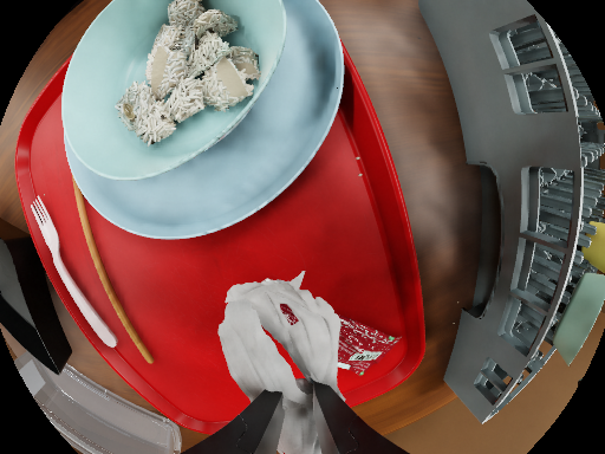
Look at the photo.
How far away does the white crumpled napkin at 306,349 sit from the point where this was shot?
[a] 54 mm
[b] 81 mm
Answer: [b] 81 mm
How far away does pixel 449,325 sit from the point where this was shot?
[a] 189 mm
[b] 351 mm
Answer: [a] 189 mm
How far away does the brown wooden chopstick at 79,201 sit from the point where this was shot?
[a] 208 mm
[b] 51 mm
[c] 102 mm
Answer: [c] 102 mm
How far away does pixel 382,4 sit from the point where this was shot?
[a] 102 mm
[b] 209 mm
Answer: [a] 102 mm
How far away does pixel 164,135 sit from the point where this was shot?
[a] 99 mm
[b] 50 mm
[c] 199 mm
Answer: [a] 99 mm
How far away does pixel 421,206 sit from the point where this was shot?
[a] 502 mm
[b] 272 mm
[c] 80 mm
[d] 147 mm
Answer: [d] 147 mm
